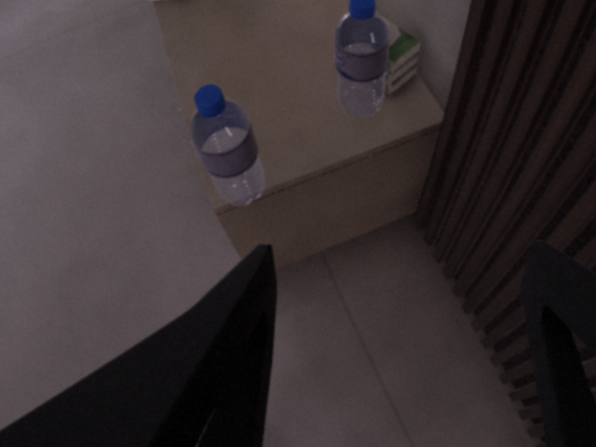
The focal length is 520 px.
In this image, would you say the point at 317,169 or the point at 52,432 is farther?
the point at 317,169

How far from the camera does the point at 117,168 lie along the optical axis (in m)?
1.044

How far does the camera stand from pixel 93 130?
1092mm

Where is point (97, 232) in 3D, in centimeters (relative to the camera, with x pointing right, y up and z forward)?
(-39.9, -2.6, 98.7)

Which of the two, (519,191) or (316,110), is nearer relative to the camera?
(519,191)

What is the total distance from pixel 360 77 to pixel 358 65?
21 millimetres

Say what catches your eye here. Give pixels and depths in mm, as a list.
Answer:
- clear water bottle (371,52): 565 mm

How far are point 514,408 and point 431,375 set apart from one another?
0.152 m

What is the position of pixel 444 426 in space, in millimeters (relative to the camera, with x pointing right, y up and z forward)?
(228, -338, 783)

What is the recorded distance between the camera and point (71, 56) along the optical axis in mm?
1199

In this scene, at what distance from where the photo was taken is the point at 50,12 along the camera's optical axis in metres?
1.287

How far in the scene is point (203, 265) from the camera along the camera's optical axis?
0.940 metres

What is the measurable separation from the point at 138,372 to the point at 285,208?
2.206 ft

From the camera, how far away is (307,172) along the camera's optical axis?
0.671 meters

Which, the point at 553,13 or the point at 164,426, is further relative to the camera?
the point at 553,13

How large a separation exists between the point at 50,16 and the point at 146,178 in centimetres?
67.4

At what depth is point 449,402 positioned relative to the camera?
798mm

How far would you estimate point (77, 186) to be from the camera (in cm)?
103.6
